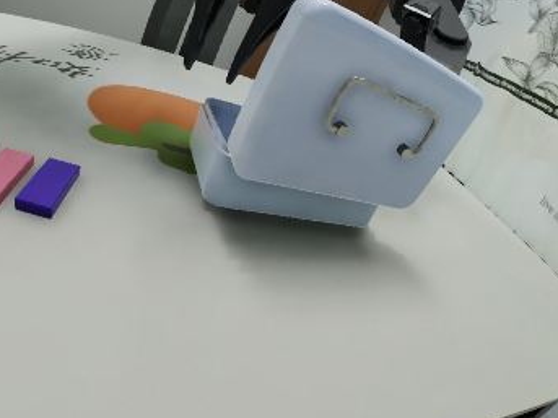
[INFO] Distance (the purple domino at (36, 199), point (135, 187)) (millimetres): 63
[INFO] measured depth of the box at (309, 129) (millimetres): 171
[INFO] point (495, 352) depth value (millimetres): 191
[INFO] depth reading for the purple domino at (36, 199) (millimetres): 152
